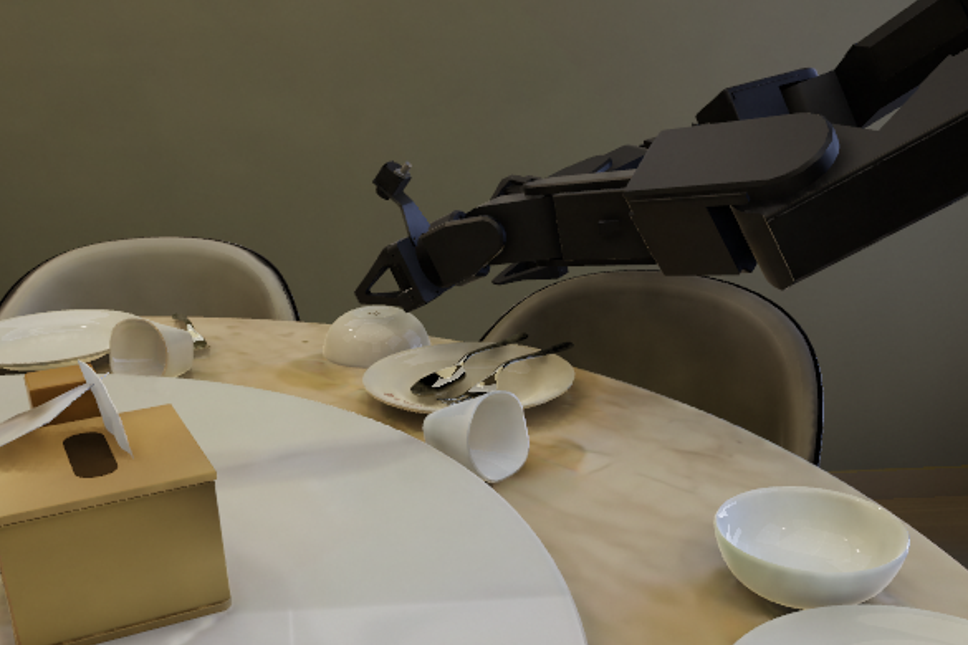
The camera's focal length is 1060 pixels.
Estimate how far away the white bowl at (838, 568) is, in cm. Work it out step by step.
Real span ≈ 11.3 cm
Edges: (720, 548), (908, 548)
Span in pixels = 908 − 720 = 188 px
Distance = focal length × real span / span in pixels = 1060 × 11.3 / 188 = 63.7 cm
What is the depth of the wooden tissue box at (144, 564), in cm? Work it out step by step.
Real span ≈ 11.8 cm
Edges: (6, 595), (224, 547)
Span in pixels = √((224 − 6)² + (595 − 547)²) = 223 px
Distance = focal length × real span / span in pixels = 1060 × 11.8 / 223 = 56.1 cm
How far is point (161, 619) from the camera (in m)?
0.615
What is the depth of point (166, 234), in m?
2.209
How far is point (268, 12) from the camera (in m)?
2.054
